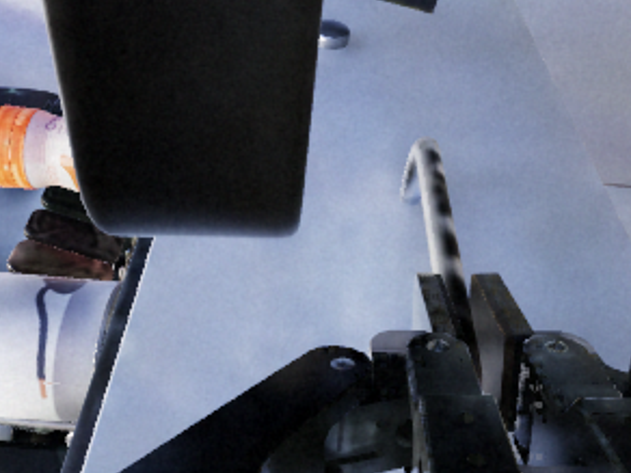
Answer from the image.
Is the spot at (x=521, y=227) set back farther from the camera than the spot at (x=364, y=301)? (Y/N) Y
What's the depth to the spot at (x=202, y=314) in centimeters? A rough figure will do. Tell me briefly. About 19 cm.
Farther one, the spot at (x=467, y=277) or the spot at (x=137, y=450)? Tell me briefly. Looks like the spot at (x=467, y=277).
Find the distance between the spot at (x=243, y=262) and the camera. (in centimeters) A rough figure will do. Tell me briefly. Looks like 21 cm.
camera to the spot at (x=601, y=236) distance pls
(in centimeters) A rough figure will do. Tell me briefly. 23 cm from the camera.
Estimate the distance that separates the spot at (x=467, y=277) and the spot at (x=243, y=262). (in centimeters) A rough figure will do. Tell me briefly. Roughly 7 cm in a straight line.
